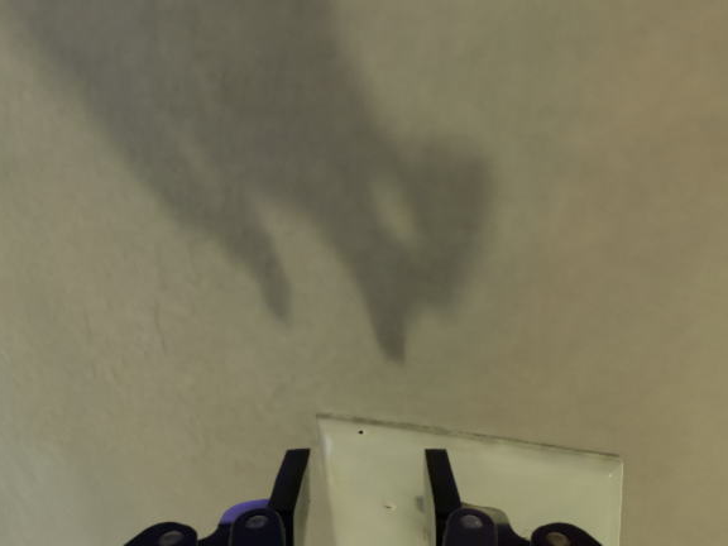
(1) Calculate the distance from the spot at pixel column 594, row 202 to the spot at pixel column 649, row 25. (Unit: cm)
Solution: That's roughly 5.2 cm.
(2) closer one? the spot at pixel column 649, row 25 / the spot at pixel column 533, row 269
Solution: The spot at pixel column 649, row 25 is closer to the camera.
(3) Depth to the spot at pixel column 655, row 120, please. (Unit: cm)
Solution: It's roughly 14.8 cm from the lens.
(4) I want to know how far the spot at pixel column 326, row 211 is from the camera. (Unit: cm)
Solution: 20.1 cm.
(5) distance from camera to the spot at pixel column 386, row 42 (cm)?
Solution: The camera is 17.3 cm from the spot at pixel column 386, row 42.
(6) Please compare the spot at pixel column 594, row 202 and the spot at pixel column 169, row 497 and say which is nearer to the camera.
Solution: The spot at pixel column 594, row 202 is closer.
